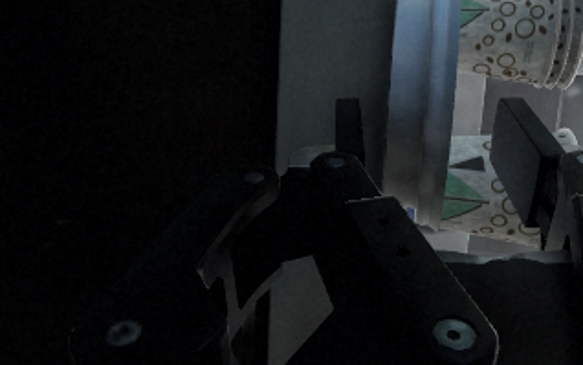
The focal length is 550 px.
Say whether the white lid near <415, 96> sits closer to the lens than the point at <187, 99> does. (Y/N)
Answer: Y
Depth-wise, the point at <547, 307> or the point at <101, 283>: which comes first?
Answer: The point at <547, 307>
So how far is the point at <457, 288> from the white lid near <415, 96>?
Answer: 3.5 in
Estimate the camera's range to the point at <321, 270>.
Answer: 5.0 in
